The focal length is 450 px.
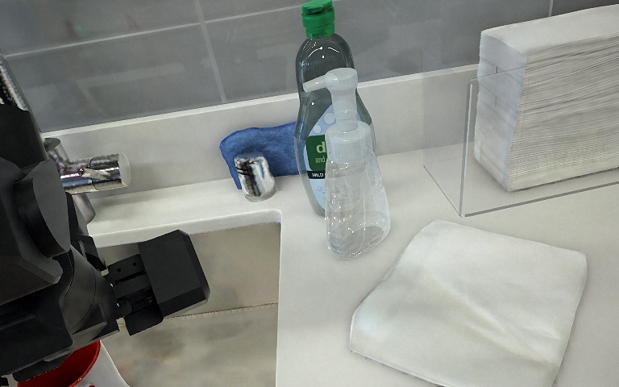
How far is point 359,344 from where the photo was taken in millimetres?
371

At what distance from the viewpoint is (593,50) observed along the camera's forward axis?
0.426 m

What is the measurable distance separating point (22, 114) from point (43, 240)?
0.422 ft

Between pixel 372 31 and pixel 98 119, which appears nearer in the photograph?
pixel 372 31

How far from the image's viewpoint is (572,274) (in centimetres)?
39.5

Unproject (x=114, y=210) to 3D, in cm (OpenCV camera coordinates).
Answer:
(-26.2, 2.2, 60.9)

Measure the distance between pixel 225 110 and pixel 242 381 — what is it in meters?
0.336

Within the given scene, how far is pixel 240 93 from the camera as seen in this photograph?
1.892ft

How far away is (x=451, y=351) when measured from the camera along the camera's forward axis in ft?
1.154

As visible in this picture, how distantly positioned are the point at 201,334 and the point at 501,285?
1.336ft

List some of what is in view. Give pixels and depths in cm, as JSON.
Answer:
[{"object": "clear bottle", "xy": [353, 210], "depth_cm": 42.3}, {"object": "napkin holder", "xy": [486, 137], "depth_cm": 43.5}, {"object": "white folded cloth", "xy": [454, 293], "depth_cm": 39.8}]

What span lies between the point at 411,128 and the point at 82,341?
17.61 inches

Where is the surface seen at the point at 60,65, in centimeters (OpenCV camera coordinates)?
(-30.1, -15.5, 55.0)

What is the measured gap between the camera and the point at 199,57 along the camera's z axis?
55.0 cm

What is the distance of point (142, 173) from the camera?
622 millimetres

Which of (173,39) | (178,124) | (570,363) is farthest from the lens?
(178,124)

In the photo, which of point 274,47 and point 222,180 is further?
point 222,180

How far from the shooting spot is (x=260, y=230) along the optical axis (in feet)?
1.877
